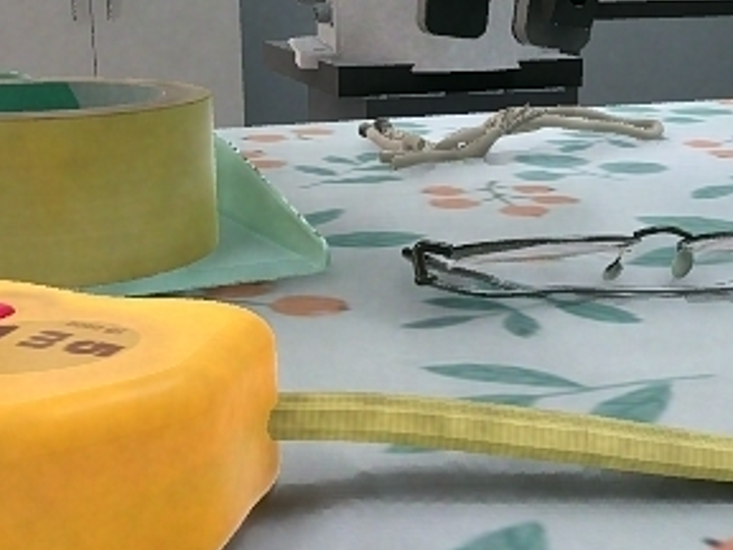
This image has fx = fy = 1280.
Would you say the beige rope at pixel (395, 146) sits under 30 cm away from the camera? True or false?
False.
dist the glasses at pixel (563, 255) to the spot at pixel (637, 184)?
15.4 cm.
How far is the spot at pixel (637, 467) located from the yellow tape roll at pixel (36, 146)?
19.6 cm.
quick check: the yellow tape roll at pixel (36, 146) or the spot at pixel (72, 85) closer to cam?
The yellow tape roll at pixel (36, 146).
